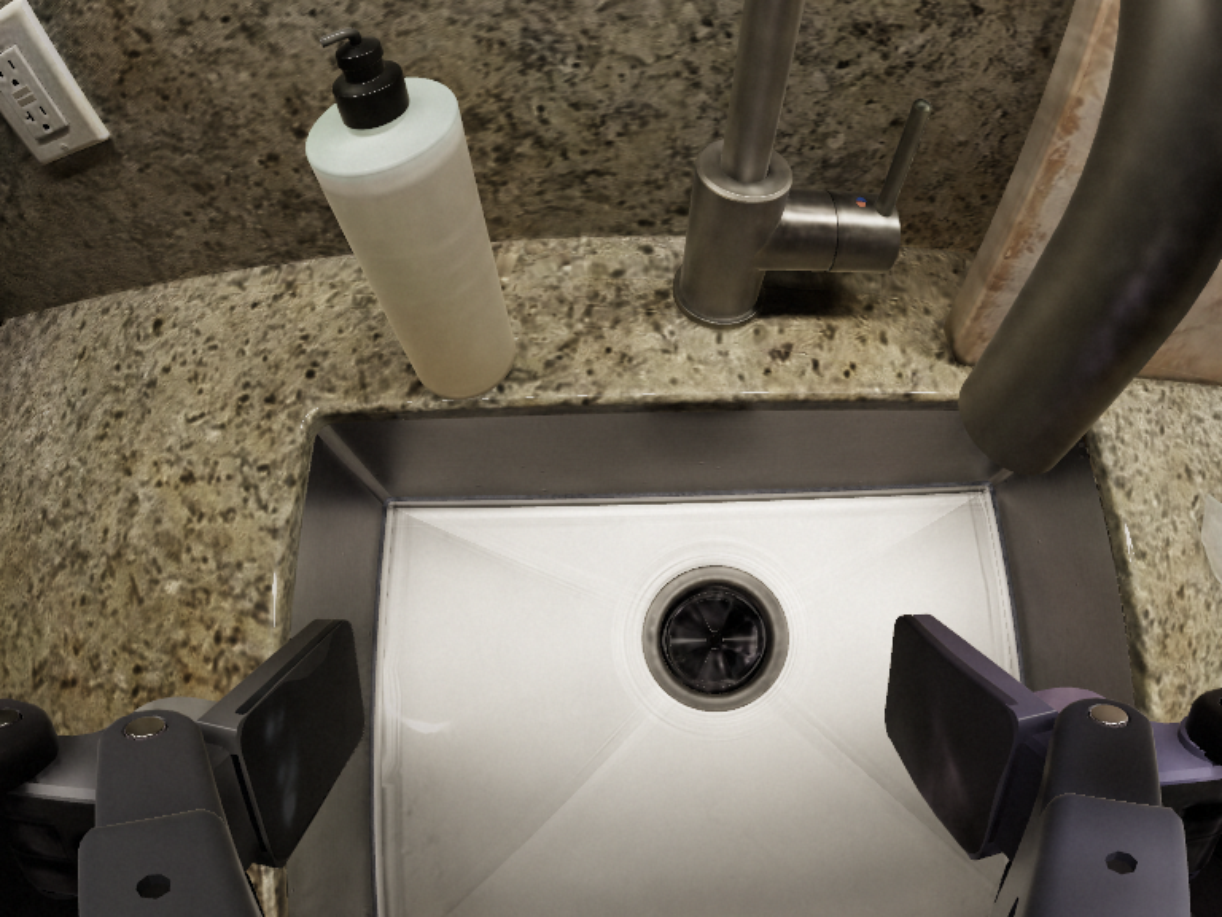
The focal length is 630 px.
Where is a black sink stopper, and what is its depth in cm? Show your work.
Position in the image: (719, 615)
Opposite edges: (713, 585), (713, 693)
Span in pixels = 693 - 585 = 108 px
Real span ~ 8.5 cm
Distance from the camera = focal length * real span / span in pixels = 630 * 8.5 / 108 = 49.6 cm
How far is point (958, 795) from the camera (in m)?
0.07
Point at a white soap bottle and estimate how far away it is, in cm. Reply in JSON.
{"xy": [392, 201], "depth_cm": 21.0}
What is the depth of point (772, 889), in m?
0.38
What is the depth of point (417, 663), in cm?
44.8
